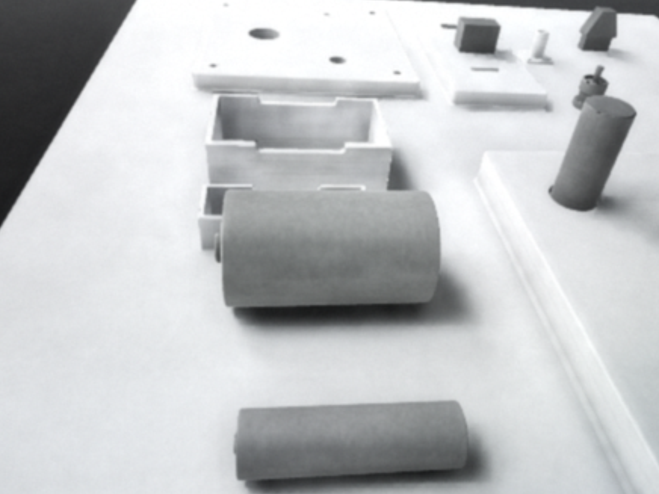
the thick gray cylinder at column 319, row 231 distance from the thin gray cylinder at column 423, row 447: 58 mm.
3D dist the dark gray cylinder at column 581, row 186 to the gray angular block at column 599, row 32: 211 mm.
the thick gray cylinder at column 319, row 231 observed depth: 145 mm.
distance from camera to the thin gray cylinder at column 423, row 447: 121 mm.
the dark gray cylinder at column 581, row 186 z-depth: 181 mm.
